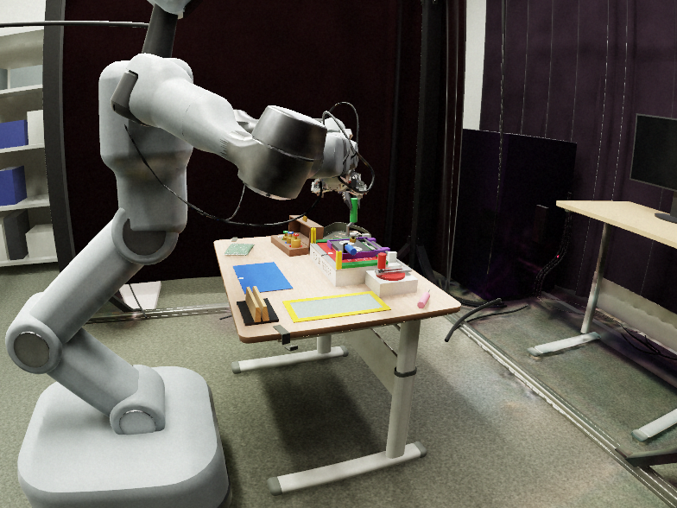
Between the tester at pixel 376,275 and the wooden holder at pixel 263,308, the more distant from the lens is the tester.
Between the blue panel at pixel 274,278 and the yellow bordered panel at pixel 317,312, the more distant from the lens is the blue panel.
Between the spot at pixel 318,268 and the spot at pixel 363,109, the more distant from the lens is the spot at pixel 363,109.
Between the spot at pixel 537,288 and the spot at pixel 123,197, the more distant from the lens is the spot at pixel 537,288.
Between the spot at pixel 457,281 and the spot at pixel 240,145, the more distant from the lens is the spot at pixel 457,281.
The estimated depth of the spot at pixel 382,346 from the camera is 138 centimetres.
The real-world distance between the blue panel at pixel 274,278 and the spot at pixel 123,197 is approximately 55 centimetres.
